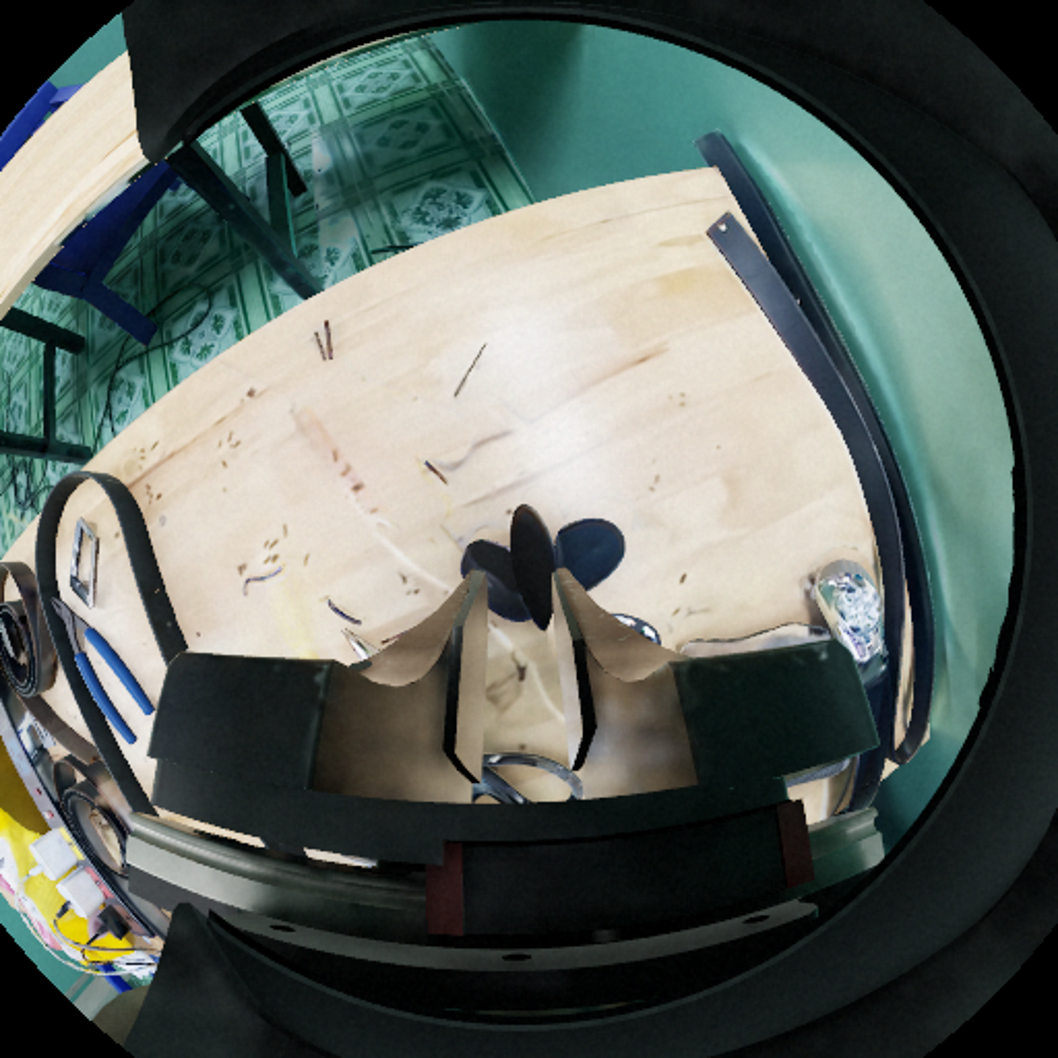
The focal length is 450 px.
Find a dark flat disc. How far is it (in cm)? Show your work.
Position in the image: (594, 556)
Edge pixels: (564, 526), (611, 573)
Span in the image = √((611 - 564)² + (573 - 526)²) = 66 px
True span ≈ 3.2 cm
Distance from the camera = focal length · true span / span in the image = 450 · 3.2 / 66 = 21.8 cm
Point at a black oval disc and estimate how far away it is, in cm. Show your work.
Position in the image: (530, 554)
Edge pixels: (533, 508), (533, 621)
Span in the image = 621 - 508 = 113 px
True span ≈ 5.5 cm
Distance from the camera = focal length · true span / span in the image = 450 · 5.5 / 113 = 21.9 cm
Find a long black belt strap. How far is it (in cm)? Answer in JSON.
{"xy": [782, 273], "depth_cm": 22.9}
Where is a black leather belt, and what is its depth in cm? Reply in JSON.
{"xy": [46, 575], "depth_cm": 21.4}
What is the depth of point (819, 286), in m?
0.251
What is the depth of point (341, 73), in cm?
73.3
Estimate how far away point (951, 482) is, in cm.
20.1
